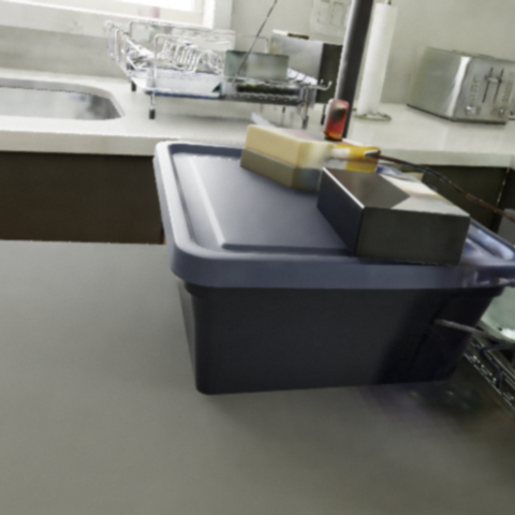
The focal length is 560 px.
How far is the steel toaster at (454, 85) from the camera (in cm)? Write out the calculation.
Actual size ≈ 33.6 cm
Edges: (412, 77), (514, 97)
Size in pixels = √((514 − 412)² + (97 − 77)²) = 104 px
Depth = focal length × actual size ÷ size in pixels = 560 × 33.6 ÷ 104 = 180.9 cm
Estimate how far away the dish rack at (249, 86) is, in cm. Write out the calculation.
Actual size ≈ 43.0 cm
Edges: (120, 67), (316, 91)
Size in pixels = √((316 − 120)² + (91 − 67)²) = 197 px
Depth = focal length × actual size ÷ size in pixels = 560 × 43.0 ÷ 197 = 122.2 cm
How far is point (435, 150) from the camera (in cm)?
132.3
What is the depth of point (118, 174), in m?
1.056
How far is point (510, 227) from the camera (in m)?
1.104
